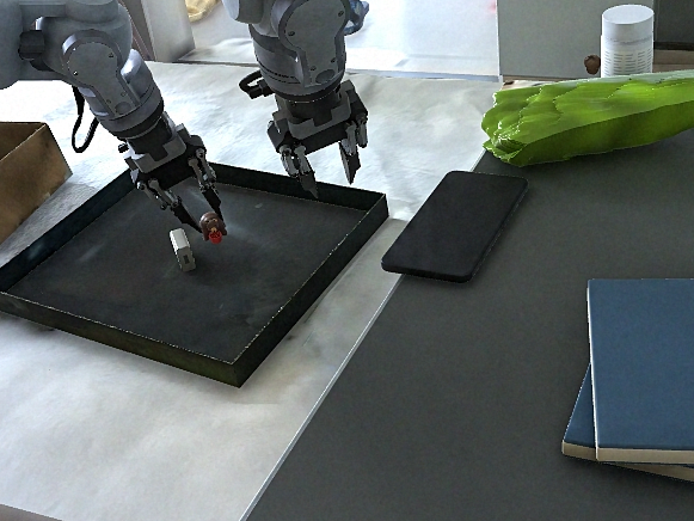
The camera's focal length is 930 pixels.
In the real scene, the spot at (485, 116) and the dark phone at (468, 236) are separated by 0.17 m, point to point.
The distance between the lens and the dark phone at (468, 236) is 0.72 m.
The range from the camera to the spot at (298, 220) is 1.21 m.
